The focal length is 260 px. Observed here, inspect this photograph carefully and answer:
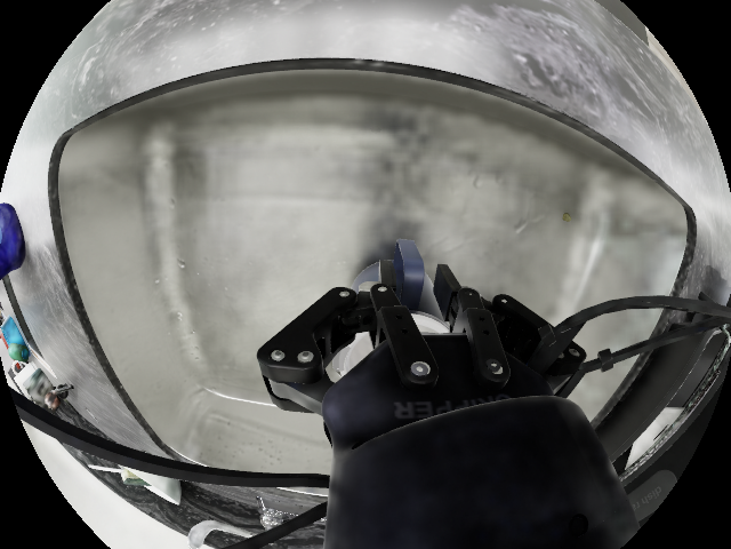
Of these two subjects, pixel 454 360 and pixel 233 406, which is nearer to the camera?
pixel 454 360

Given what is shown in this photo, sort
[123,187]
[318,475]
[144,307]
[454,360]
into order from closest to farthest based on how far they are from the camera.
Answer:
1. [318,475]
2. [454,360]
3. [123,187]
4. [144,307]

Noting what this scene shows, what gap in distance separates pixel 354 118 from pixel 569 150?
0.21 metres

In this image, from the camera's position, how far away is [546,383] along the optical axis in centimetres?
7.2

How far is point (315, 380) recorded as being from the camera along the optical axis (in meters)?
0.08

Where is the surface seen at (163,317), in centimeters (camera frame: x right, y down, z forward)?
(-25.8, 5.5, 25.7)

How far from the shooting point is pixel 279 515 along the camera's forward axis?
0.740 feet

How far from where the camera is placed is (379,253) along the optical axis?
0.829ft

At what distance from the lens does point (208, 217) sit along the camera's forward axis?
23.5 cm

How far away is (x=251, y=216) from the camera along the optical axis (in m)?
0.24

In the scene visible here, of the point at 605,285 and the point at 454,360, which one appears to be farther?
the point at 605,285

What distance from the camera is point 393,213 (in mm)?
235

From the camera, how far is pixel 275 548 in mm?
211

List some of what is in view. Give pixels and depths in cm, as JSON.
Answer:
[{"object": "faucet handle", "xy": [222, 527], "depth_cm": 17.7}]

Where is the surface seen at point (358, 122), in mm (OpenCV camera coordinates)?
(-6, -130, 196)

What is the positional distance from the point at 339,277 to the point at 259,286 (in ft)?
0.30

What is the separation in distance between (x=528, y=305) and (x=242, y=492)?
45.7 centimetres

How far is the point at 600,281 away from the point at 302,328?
0.31 meters
